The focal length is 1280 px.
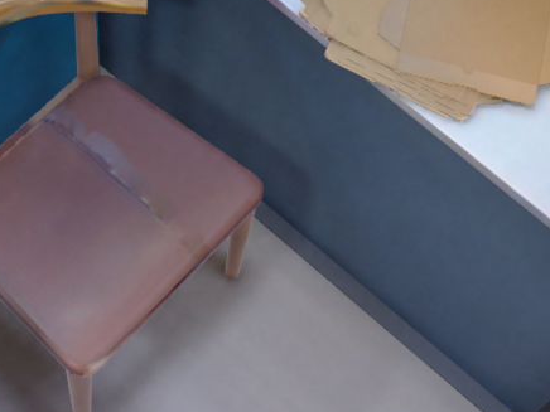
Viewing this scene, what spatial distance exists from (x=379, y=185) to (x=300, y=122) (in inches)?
7.80

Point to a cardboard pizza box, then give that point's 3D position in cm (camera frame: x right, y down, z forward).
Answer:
(456, 17), at (30.4, -31.8, 215.5)

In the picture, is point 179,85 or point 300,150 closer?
point 300,150

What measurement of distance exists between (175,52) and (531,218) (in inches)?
34.75

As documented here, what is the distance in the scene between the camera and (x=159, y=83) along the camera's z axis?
284.0cm

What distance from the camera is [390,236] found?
2579 mm

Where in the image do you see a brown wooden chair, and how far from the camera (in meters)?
(116, 227), 2.319 meters

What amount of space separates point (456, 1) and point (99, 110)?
703 mm

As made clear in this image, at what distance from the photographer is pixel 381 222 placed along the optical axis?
8.408 feet

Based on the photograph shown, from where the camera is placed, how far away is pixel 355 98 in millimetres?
2288

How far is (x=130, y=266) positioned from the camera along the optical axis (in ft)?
7.52

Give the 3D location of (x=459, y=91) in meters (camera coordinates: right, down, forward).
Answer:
(0.302, -0.188, 2.100)

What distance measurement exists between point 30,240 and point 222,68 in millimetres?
550

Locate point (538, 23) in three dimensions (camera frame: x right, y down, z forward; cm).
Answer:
(44.4, -30.9, 216.9)

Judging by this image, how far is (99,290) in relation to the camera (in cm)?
226.6

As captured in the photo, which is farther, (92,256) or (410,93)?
(92,256)

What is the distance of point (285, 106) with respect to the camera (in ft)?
8.19

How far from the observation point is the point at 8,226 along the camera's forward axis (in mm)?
2295

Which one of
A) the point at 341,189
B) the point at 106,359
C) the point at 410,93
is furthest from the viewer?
the point at 341,189
